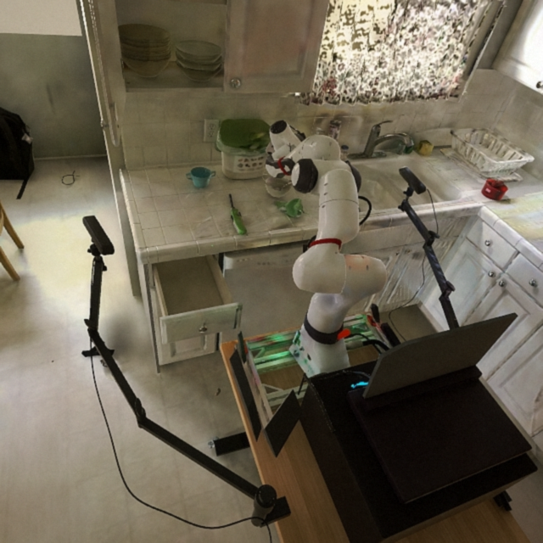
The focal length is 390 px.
Input: Is the drawer at column 199, row 291 less than 3m from the camera? True or false?
Output: True
Input: In terms of depth, which comes first from the camera: the laptop at column 411, row 411 or the bin at column 252, row 141?
Output: laptop
Input: What depth would a depth sensor at the camera report for the spot at column 404, row 283, in m?
Output: 2.38
Input: Camera-to-dish rack at column 502, row 169 range, in m?
Output: 2.29
Input: If you measured from the camera, would the spot at column 497, row 361 or the spot at column 267, row 503 be closer?
Output: spot at column 267, row 503
